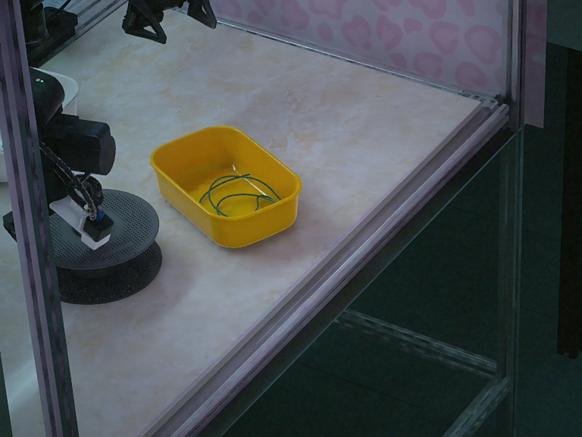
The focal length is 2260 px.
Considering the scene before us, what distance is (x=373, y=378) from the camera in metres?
4.308

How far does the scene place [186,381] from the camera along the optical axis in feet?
10.265

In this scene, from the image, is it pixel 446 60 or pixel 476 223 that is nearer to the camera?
pixel 446 60

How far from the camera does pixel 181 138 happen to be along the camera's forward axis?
350.8 cm

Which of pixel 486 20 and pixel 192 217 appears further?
pixel 486 20

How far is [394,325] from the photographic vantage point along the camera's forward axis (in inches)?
164.91

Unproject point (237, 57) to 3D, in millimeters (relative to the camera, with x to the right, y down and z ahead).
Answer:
(-91, -273, 3827)

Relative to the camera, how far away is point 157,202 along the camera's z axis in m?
3.487

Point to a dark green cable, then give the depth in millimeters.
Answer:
(235,177), 3510 millimeters

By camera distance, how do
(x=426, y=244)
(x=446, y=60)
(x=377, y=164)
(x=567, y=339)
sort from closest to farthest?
(x=377, y=164) → (x=446, y=60) → (x=567, y=339) → (x=426, y=244)

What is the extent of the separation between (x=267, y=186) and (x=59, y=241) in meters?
0.346

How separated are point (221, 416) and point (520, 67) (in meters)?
0.874

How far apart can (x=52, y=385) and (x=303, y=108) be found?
3.472 ft

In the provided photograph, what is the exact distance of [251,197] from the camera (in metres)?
3.482

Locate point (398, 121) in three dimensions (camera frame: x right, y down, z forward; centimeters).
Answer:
(17.3, -15.7, 364.6)

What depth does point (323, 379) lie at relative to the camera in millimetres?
4313

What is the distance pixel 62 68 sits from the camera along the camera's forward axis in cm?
381.9

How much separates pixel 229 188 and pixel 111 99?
0.343 m
